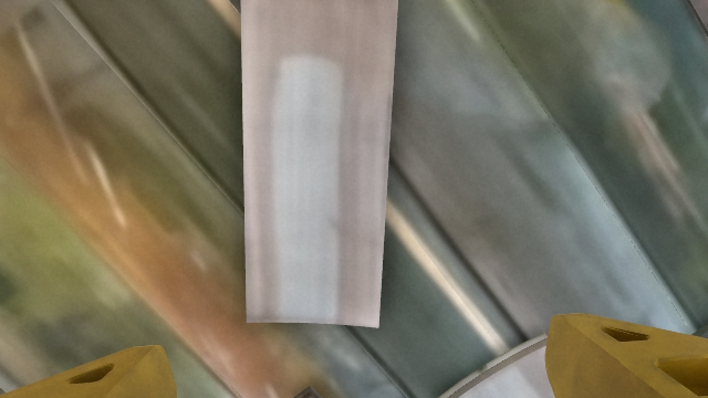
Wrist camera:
The z-distance from the camera to the spot at pixel (493,108) is 15.7 cm.
As far as I can tell, the spot at pixel (167,161) is 16.2 cm from the camera.
The bamboo scrap at (328,74) lies at roughly 14.7 cm from the camera.
Looking through the camera, the spot at pixel (486,70) is about 15.5 cm away.
The straight-line distance between the spot at pixel (493,108) and the spot at pixel (363,83) is 4.3 cm.
In this image, the depth of the spot at pixel (542,8) is roughly 15.1 cm.
